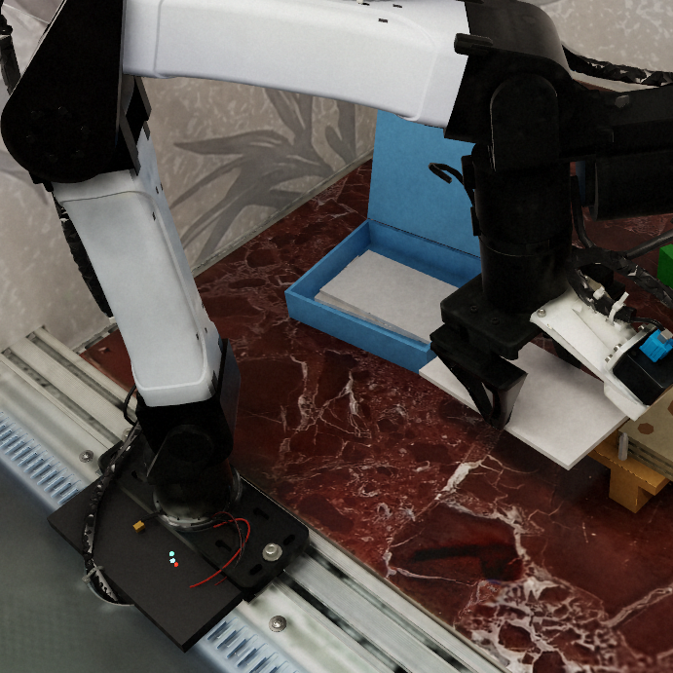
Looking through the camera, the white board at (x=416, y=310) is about 978 millimeters away.
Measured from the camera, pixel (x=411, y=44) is 534 millimeters away.
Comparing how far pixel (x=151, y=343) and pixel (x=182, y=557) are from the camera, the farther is pixel (x=182, y=557).
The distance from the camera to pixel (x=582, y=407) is 720 millimeters.
